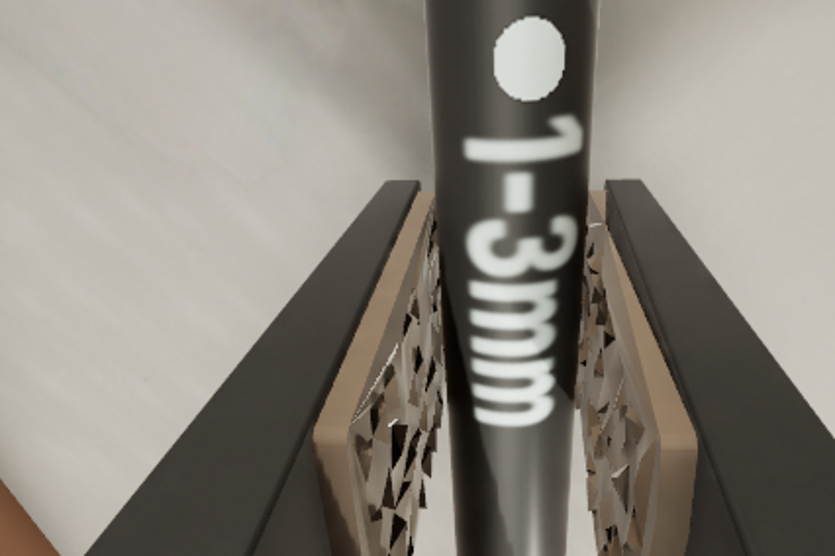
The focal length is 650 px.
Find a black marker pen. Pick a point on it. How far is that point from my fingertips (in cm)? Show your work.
Where the fingertips would meet: at (511, 285), depth: about 8.0 cm
Black marker pen: at (494, 153), depth: about 5.8 cm
Forward = object depth - fingertip depth = 5.8 - 8.0 = -2.2 cm
Right of the fingertips: about -0.3 cm
Down from the fingertips: about -1.0 cm
Straight-line distance = sqrt(forward^2 + right^2 + down^2) = sqrt((-2.2)^2 + (-0.3)^2 + (-1.0)^2) = 2.4 cm
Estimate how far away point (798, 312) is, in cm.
10.7
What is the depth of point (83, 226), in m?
0.104
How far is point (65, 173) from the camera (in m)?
0.100
